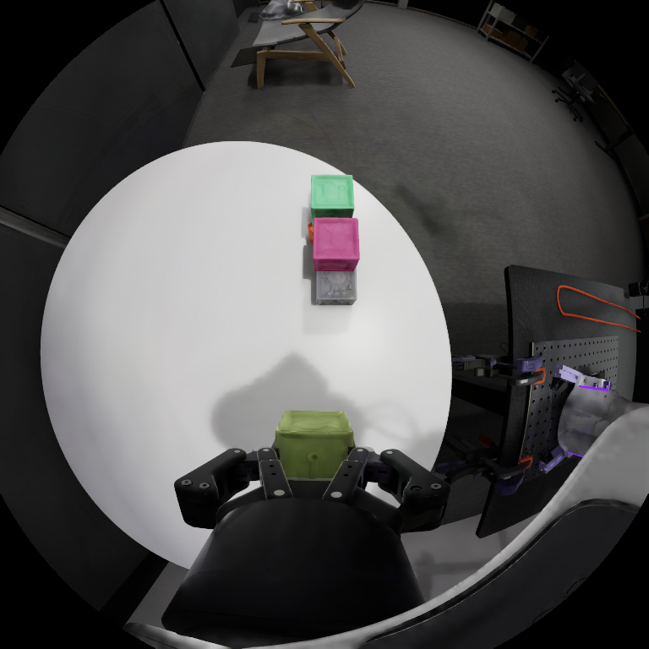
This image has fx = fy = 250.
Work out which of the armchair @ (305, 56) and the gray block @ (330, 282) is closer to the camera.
gray block
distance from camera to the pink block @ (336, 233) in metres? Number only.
0.282
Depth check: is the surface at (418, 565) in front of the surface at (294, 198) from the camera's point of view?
no
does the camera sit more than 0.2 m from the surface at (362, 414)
yes
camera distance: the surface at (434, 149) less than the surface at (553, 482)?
no
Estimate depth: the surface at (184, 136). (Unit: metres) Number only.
1.170
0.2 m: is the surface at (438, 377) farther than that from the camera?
yes
